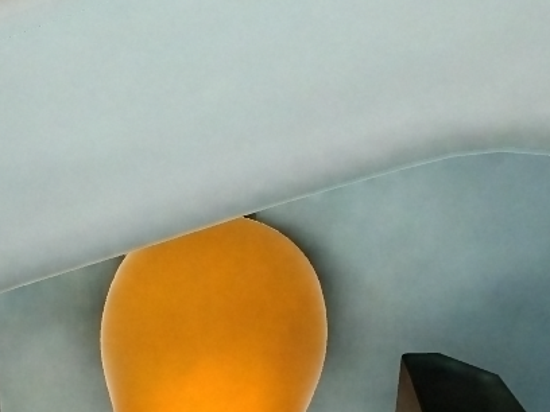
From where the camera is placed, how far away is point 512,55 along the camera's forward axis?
9.1 centimetres

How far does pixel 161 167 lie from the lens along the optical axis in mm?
94

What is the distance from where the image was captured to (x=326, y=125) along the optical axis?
0.093 metres

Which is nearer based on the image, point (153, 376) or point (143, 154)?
point (143, 154)

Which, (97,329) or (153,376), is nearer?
(153,376)

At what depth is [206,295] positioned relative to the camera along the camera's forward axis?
0.142 metres

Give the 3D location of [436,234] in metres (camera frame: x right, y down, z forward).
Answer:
(0.023, 0.004, 0.161)

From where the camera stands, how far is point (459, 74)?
0.092m

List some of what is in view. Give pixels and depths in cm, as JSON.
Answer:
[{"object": "orange yellow toy food", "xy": [204, 314], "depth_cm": 14.0}]

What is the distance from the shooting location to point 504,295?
0.544ft

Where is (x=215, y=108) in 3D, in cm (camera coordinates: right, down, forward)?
(-0.5, -0.8, 9.2)

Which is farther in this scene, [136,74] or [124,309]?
[124,309]

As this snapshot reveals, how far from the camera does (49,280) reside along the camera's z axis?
6.37 inches

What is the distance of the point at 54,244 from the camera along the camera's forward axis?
0.098 m

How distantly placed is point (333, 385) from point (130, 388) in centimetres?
4.4
